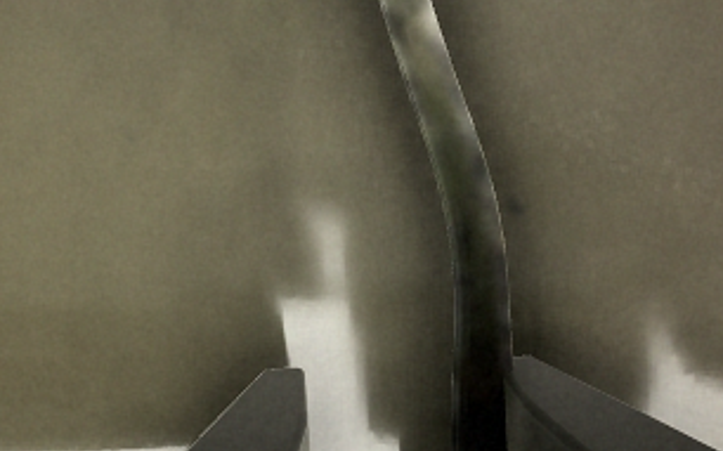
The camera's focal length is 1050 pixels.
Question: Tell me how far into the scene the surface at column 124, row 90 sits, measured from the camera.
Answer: 11.3cm

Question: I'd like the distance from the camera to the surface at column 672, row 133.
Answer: 11.6cm

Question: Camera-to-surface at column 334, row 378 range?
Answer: 11.3cm

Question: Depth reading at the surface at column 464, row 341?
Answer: 10.1cm

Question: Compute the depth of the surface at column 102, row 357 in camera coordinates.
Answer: 11.1cm

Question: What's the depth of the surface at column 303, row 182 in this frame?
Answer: 11.3cm

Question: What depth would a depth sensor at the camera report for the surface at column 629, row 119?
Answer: 11.6cm

